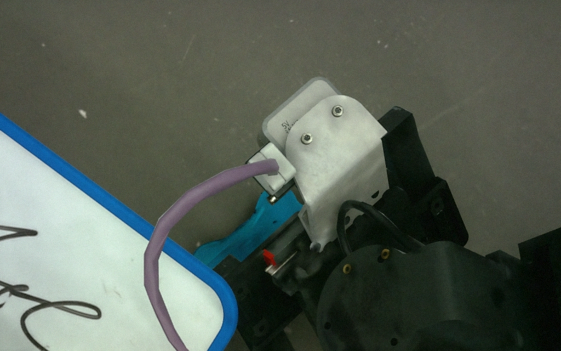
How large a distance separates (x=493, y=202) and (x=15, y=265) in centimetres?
29.8

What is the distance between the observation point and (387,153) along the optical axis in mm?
864

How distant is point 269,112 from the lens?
1004 millimetres

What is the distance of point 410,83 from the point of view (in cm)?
101.5

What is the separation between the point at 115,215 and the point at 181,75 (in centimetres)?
22.8

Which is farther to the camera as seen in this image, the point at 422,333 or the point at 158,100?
the point at 158,100

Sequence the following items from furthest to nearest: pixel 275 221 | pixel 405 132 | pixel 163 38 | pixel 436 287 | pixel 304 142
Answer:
pixel 163 38 > pixel 275 221 > pixel 405 132 > pixel 304 142 > pixel 436 287

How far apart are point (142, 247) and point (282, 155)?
3.28 inches

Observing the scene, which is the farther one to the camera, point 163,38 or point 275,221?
point 163,38

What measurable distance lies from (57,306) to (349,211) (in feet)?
0.483

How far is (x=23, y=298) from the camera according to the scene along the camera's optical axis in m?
0.826

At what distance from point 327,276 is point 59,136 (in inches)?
9.13

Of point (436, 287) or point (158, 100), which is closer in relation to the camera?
point (436, 287)

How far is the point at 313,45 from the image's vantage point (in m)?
1.024

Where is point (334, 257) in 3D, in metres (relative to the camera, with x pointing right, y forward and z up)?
(0.026, 0.831, -0.040)

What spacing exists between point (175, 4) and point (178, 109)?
0.071m

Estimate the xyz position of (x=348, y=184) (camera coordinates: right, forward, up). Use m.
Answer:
(0.032, 0.802, -0.004)

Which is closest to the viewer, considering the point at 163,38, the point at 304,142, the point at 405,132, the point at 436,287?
the point at 436,287

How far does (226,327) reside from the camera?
0.788 m

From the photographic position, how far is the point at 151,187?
98.2 centimetres

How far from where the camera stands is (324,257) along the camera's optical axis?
82.9cm

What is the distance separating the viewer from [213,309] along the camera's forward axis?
2.595 ft

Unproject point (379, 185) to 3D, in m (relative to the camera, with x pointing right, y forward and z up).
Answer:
(0.048, 0.827, -0.005)
